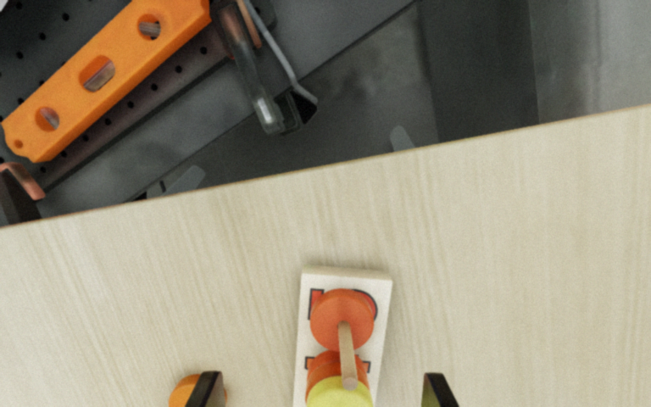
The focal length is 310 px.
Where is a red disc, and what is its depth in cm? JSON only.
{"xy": [327, 304], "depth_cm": 17.0}
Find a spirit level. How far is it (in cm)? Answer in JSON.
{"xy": [64, 116], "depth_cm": 23.8}
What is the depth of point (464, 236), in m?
0.184
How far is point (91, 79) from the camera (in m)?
0.233
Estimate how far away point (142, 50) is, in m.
0.225
